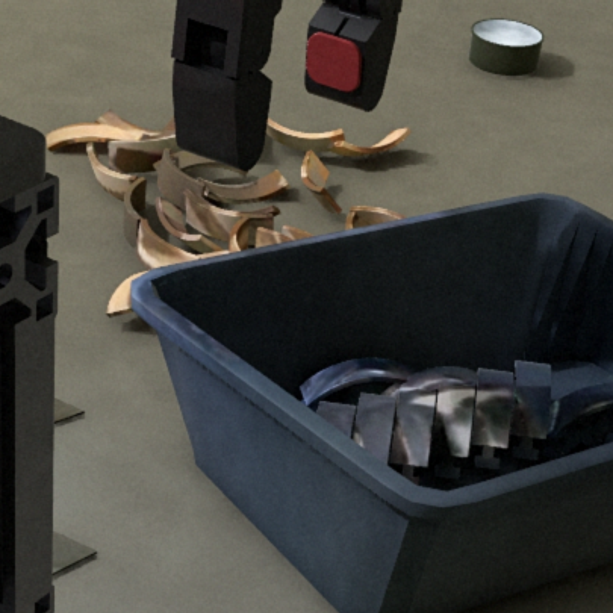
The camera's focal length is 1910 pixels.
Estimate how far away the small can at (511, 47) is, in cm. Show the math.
True size: about 5.8 cm
Edge pixels: (470, 44), (540, 50)
Size in pixels = sqrt((540 - 470)^2 + (50 - 44)^2) = 70 px
Depth = focal length * true size / size in pixels = 1910 * 5.8 / 70 = 158.3 cm
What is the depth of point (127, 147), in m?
1.340
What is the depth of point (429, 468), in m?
1.074
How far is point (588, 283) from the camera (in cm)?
117.1
